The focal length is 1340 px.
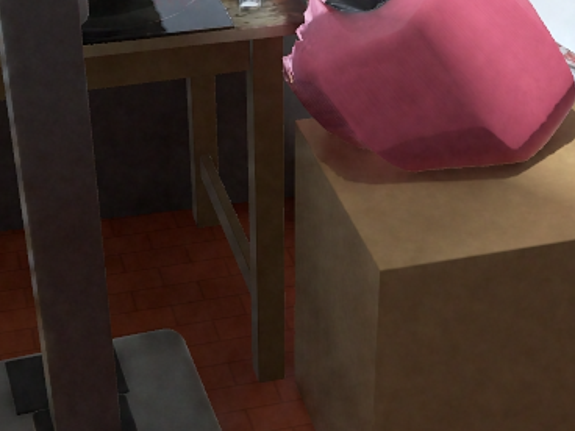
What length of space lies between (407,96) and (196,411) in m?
0.672

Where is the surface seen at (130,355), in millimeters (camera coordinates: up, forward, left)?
(-257, 2471, 289)

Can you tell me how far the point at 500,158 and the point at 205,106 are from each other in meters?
0.972

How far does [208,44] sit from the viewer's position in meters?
2.290

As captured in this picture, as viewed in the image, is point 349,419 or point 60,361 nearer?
point 60,361

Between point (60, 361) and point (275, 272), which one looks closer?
point (60, 361)

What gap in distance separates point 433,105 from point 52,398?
0.753 m

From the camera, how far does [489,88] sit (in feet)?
7.062

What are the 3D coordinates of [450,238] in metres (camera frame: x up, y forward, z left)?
(-0.035, 2.056, -0.251)

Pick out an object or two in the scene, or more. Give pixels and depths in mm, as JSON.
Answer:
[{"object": "pink sack", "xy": [436, 71], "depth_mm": 2100}, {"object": "cardboard box", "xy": [464, 324], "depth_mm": 2085}]

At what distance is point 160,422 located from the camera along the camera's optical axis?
91.14 inches

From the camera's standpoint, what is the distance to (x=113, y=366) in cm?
208.0

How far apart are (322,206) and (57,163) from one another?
1.821 feet

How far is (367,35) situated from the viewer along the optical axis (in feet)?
6.931

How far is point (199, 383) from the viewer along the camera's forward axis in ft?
7.945

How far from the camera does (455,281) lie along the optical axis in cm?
203.4

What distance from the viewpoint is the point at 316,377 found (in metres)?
2.498
